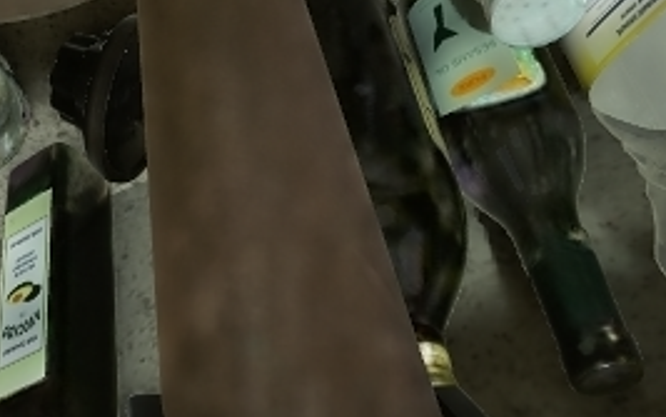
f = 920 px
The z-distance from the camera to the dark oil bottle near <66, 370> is forty-eight centimetres.
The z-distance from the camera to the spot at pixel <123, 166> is fifty centimetres.
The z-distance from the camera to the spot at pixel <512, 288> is forty-nine centimetres.
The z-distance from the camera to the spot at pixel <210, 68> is nineteen centimetres.
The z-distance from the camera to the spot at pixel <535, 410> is forty-five centimetres.
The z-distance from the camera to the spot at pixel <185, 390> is fourteen centimetres.
